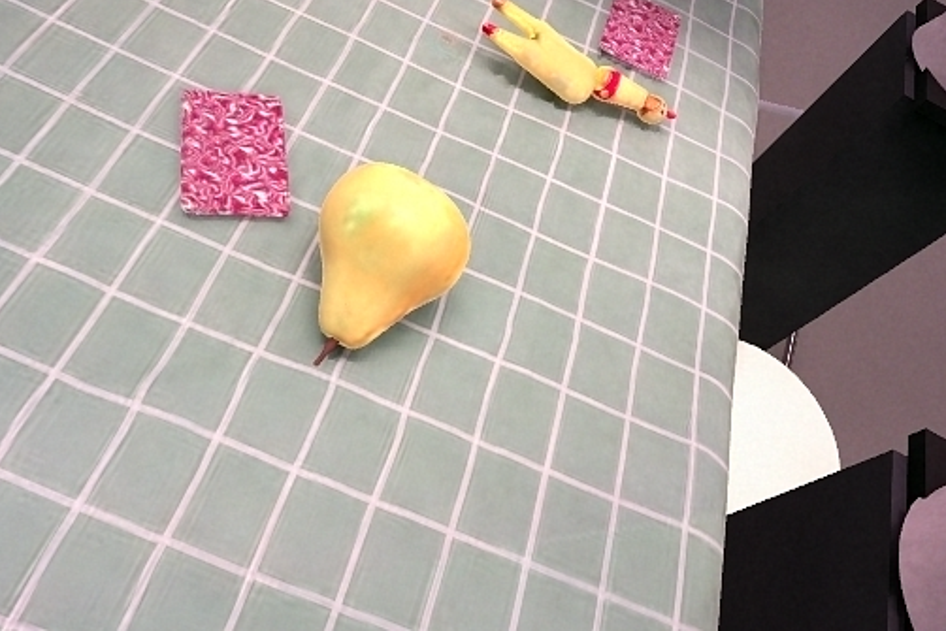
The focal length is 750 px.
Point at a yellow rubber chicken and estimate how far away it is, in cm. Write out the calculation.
Pixel: (588, 80)
Opposite edges: (559, 95), (585, 56)
Size in pixels = √((585 − 559)² + (95 − 56)²) = 47 px
Real size ≈ 3.1 cm
Depth = focal length × real size ÷ size in pixels = 750 × 3.1 ÷ 47 = 49.5 cm
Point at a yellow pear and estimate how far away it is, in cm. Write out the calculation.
Pixel: (385, 210)
Opposite edges: (322, 262), (463, 268)
Size in pixels = √((463 − 322)² + (268 − 262)²) = 141 px
Real size ≈ 6.8 cm
Depth = focal length × real size ÷ size in pixels = 750 × 6.8 ÷ 141 = 36.2 cm
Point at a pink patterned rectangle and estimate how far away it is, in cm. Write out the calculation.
Pixel: (628, 29)
Opposite edges: (609, 18), (674, 48)
Size in pixels = √((674 − 609)² + (48 − 18)²) = 72 px
Real size ≈ 5.6 cm
Depth = focal length × real size ÷ size in pixels = 750 × 5.6 ÷ 72 = 58.3 cm
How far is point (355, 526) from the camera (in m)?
0.33
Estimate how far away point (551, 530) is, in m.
0.36
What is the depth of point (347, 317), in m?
0.35
